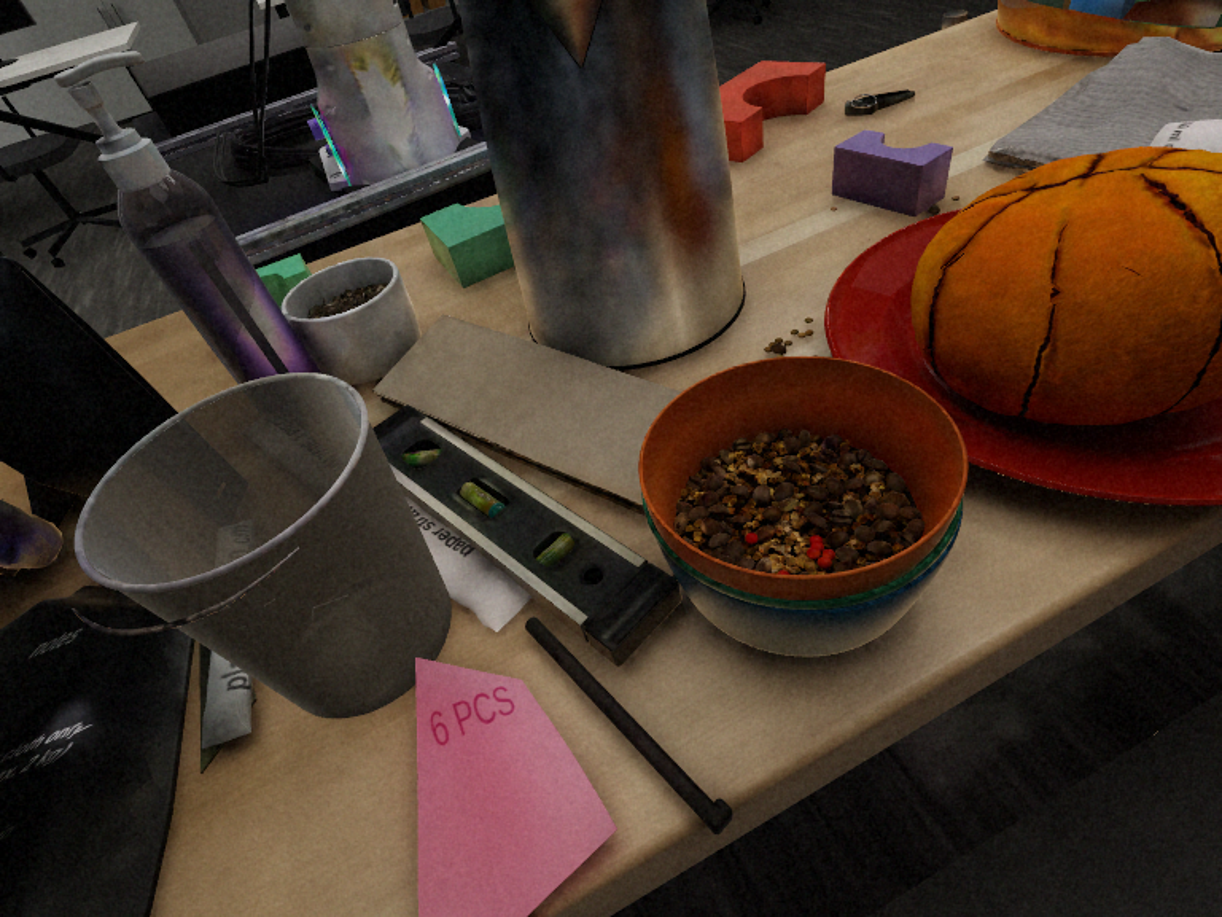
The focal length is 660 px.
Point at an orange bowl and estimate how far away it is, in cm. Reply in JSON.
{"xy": [761, 503], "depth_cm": 28.1}
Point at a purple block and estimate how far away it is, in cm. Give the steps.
Location: (888, 169)
Edge pixels: (834, 162), (946, 184)
Apparent size = sqrt((946 - 834)^2 + (184 - 162)^2) = 114 px
Real size ≈ 8.3 cm
Distance from the camera = focal length * real size / apparent size = 660 * 8.3 / 114 = 48.1 cm
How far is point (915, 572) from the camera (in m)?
0.219
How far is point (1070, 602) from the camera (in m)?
0.265
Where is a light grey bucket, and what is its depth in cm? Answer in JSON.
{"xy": [352, 602], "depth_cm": 23.5}
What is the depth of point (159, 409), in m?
0.342
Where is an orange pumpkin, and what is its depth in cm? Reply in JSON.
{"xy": [1114, 265], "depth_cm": 25.4}
